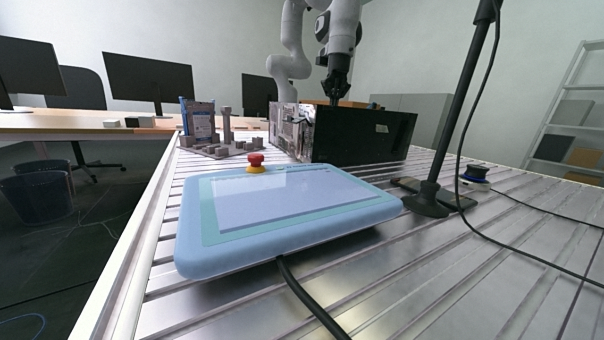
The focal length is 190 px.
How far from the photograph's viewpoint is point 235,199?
0.786 feet

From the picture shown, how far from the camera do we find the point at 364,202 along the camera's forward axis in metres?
0.260

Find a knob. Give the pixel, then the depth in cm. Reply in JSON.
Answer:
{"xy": [470, 176], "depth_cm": 49.0}

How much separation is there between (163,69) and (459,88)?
2.114 m

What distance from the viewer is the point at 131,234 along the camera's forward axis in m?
0.230

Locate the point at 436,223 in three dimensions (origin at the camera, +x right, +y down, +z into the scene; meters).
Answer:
(0.235, 0.093, 0.324)

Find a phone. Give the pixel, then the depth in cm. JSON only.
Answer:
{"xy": [415, 184], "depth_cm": 44.7}

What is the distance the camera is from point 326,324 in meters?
0.142

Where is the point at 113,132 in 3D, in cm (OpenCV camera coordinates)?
(-106.1, -20.9, 105.0)

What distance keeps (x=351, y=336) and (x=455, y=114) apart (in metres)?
0.340

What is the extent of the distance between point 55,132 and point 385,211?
155.1cm

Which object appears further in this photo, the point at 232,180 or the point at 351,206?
the point at 232,180

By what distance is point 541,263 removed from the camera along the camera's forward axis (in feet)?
0.787

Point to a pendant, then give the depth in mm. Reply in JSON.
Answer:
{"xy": [235, 208], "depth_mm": 219}

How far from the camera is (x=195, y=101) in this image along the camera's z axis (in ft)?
2.008

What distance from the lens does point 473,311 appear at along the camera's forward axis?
17.2 cm

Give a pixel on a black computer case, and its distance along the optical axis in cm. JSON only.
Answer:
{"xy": [344, 124], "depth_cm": 52.6}

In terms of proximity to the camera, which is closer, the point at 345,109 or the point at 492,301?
the point at 492,301

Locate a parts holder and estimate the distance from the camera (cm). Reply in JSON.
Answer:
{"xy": [209, 151], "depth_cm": 55.8}

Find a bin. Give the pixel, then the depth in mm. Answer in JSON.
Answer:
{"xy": [48, 193], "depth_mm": 1256}

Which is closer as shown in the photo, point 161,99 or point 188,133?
point 188,133

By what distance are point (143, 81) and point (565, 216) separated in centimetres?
239.3

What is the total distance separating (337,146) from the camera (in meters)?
0.539
